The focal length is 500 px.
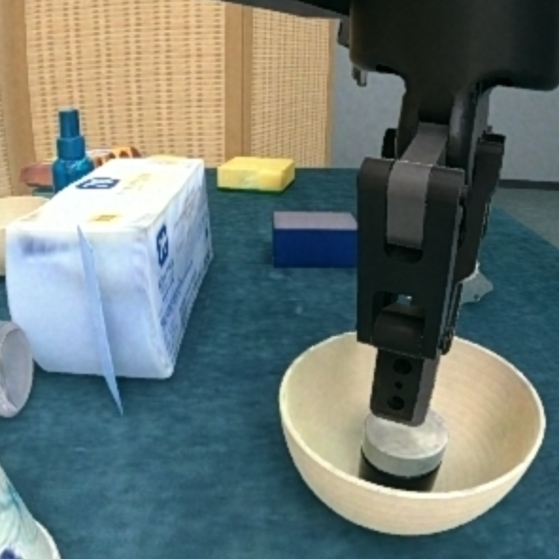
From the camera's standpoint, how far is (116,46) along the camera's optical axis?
893mm

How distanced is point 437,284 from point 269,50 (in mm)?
1025

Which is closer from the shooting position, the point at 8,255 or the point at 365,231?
the point at 365,231

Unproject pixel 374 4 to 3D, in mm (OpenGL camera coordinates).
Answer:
(28, 80, -128)

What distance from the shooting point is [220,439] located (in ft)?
0.87

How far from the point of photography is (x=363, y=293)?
0.13 metres

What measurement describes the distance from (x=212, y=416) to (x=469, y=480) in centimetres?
14.8

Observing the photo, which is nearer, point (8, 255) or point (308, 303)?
point (8, 255)

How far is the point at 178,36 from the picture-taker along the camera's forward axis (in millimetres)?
902

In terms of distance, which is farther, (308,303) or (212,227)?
(212,227)

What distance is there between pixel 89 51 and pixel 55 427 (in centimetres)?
86.9

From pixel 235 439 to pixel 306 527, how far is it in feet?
0.23

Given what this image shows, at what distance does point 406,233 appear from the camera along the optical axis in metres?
0.12

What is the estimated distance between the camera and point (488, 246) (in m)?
0.55

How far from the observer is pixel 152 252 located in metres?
0.29

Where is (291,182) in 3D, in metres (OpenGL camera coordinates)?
(0.019, 0.155, -0.782)

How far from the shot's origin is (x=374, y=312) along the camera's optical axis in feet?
0.46

